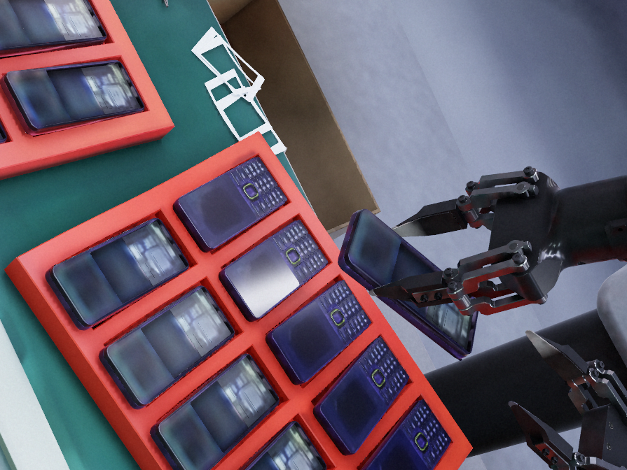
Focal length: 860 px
The distance from the camera to the phone @ (371, 253) is 59.9 centimeters.
The z-distance from the camera to pixel (167, 314) is 69.4 centimeters.
The photo places pixel (111, 376) at a depth of 63.7 centimeters.
The distance between the lens and pixel (366, 293) is 85.0 centimeters.
Between pixel (442, 100) and pixel (237, 267), the object deeper in the scene is pixel (442, 100).
Seen from the camera, pixel (134, 232) lies at a depth of 70.8 centimeters.
Seen from the camera, pixel (139, 247) lies at a depth of 70.3 centimeters.
